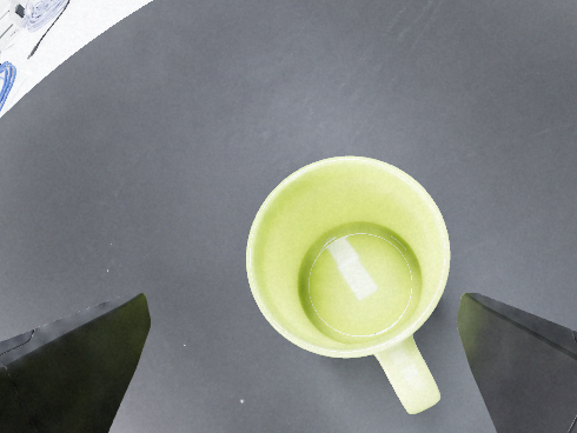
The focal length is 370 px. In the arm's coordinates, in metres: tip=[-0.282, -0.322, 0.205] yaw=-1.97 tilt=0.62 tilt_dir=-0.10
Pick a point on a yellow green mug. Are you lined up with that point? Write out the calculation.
Yellow green mug: at (340, 226)
Where the gripper would land if it went straight down: (352, 331)
Offset right in the picture ≈ -0.004 m
Offset up in the picture ≈ 0.067 m
Picture right, in the arm's axes = (cos(yaw), sin(yaw)) = (cos(-1.97), sin(-1.97)) = (-0.389, -0.921)
Picture up, in the arm's axes = (-sin(yaw), cos(yaw)) = (0.921, -0.389)
Move = offset right × picture right + offset up × picture up = -0.004 × (-0.389, -0.921) + 0.067 × (0.921, -0.389) = (0.063, -0.022) m
Target = tip + move = (-0.282, -0.322) + (0.063, -0.022) = (-0.219, -0.344) m
Distance to move = √(0.063² + (-0.022)²) = 0.067 m
Lined up (within 0.02 m)? 0.067 ≥ 0.02, so no
